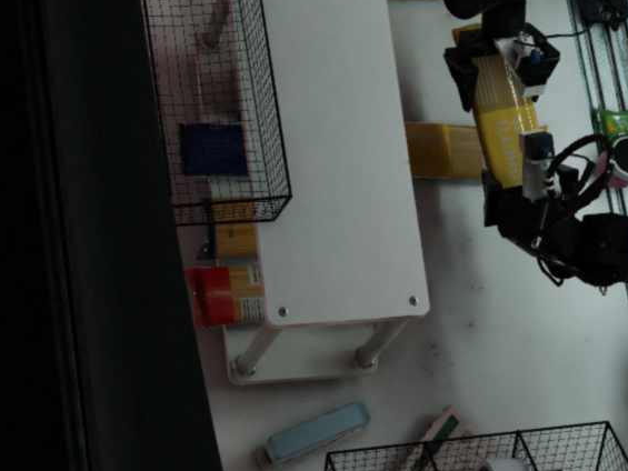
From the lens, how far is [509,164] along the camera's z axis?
8.566 ft

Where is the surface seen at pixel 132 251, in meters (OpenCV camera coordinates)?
(-0.189, 0.017, 2.072)

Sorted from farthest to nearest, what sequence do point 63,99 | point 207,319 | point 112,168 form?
point 63,99, point 207,319, point 112,168

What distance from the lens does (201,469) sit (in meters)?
1.748

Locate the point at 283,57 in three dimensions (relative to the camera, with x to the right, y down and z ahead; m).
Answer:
(-0.036, -0.216, 2.411)

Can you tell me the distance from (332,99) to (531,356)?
21.10 inches

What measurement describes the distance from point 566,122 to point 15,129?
1.097 meters

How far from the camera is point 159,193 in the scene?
5.810ft

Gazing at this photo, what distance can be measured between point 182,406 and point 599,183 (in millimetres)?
783

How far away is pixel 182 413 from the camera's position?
1819 millimetres

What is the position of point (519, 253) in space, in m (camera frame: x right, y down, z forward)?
(0.287, 0.026, 2.768)

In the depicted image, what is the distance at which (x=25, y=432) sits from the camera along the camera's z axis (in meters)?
3.330

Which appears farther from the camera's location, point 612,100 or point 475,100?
point 612,100

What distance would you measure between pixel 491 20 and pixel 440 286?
1.278 feet

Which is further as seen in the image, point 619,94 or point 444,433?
point 619,94

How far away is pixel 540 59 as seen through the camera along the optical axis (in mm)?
2518

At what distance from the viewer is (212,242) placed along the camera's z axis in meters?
2.595

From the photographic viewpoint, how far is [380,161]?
2.393 metres

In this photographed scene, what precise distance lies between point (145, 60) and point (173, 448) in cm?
39.7

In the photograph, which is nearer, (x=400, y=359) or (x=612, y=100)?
(x=400, y=359)

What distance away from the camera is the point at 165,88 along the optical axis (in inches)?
108.08

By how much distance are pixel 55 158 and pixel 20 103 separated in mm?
117

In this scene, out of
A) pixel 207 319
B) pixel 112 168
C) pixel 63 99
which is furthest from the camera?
pixel 63 99
